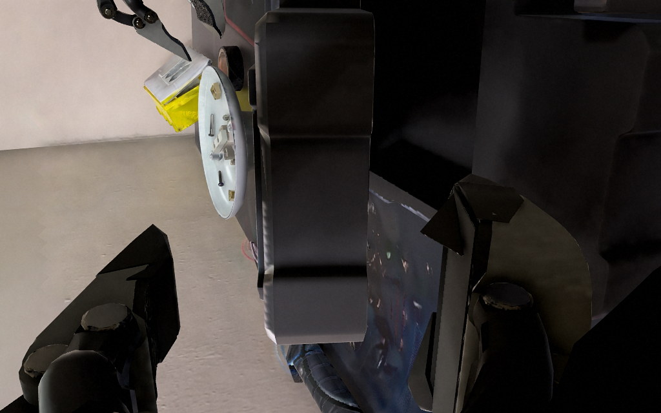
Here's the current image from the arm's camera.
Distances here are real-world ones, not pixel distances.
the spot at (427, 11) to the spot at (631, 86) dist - 147 mm
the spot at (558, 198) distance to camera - 191 mm
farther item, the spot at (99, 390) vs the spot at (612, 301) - the spot at (612, 301)
